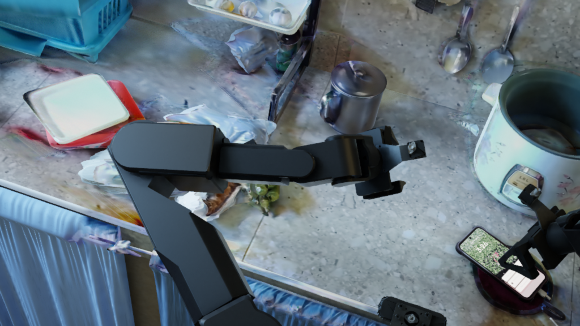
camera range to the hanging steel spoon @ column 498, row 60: 4.9 ft
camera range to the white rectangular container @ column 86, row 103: 4.7 ft
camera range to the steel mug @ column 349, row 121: 4.9 ft
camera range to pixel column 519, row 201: 4.5 ft
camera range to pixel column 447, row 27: 4.9 ft
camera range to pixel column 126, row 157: 3.5 ft
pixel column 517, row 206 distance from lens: 4.6 ft
